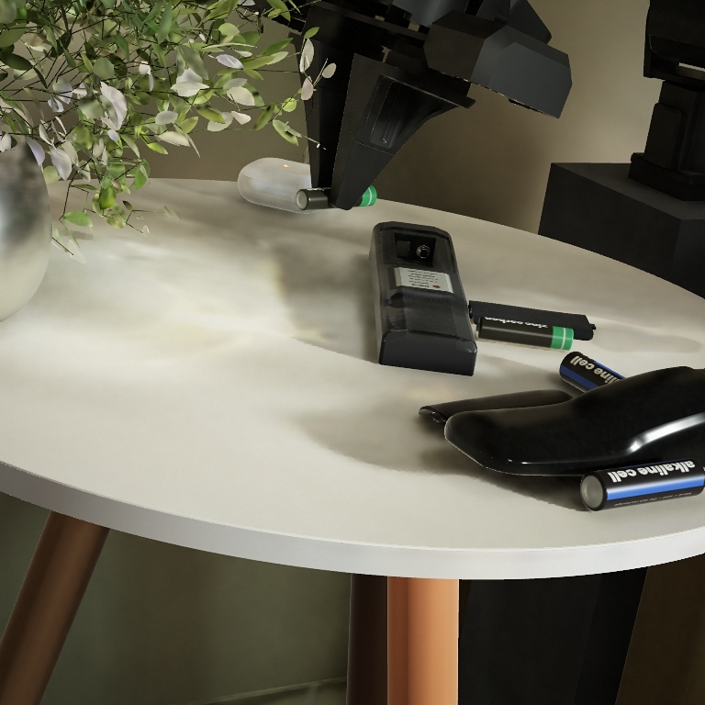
I'm wondering how far the leafy plant at (x=93, y=70) is from the matte black remote at (x=406, y=276).
A) 0.090 metres
B) 0.376 metres
C) 0.185 metres
Answer: C
How far into the scene is the leafy plant at (x=93, y=70), counting from the camera?
A) 1.275 metres
B) 0.591 metres
Answer: B
The point at (x=632, y=603) or the matte black remote at (x=406, y=276), which one's closer?
A) the matte black remote at (x=406, y=276)
B) the point at (x=632, y=603)
Answer: A
How far does the black battery at (x=307, y=196) lie from the point of view of this shot?
A) 0.337 metres
B) 0.710 metres
C) 1.032 metres
D) 0.489 metres
Answer: B
Which object has the greater depth, the point at (x=557, y=437) or the point at (x=687, y=598)?
A) the point at (x=687, y=598)
B) the point at (x=557, y=437)
Answer: A
What's the distance to the point at (x=680, y=674) from the camera position?
A) 1.018 metres
B) 1.921 metres
Answer: A
